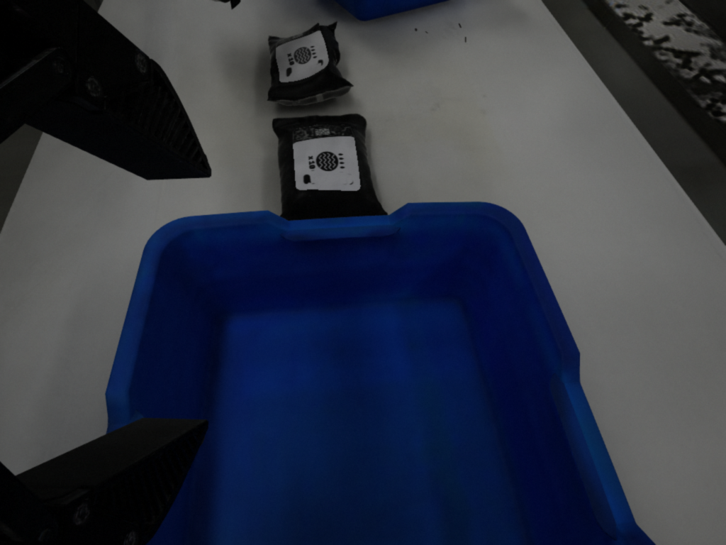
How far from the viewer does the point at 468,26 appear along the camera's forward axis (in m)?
0.619

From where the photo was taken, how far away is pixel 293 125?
441 millimetres

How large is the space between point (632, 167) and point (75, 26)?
48.9cm

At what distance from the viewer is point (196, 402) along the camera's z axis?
29.4cm

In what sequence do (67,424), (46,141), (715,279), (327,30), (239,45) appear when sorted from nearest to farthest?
(67,424) → (715,279) → (46,141) → (327,30) → (239,45)

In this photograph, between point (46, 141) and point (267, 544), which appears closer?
point (267, 544)

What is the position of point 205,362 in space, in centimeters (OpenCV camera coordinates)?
(-10.5, 6.0, 31.3)

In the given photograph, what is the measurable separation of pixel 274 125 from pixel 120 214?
0.158m

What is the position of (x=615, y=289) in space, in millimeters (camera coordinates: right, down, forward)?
(201, 14, 374)

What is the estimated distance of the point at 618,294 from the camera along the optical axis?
371mm

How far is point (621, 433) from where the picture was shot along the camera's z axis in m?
0.305

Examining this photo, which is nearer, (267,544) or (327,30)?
(267,544)

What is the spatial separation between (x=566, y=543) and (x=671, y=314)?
8.38 inches

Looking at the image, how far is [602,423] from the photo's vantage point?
0.309 m

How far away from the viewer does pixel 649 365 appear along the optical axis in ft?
1.099

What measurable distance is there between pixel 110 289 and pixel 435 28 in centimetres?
50.7

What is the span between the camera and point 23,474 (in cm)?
12.1
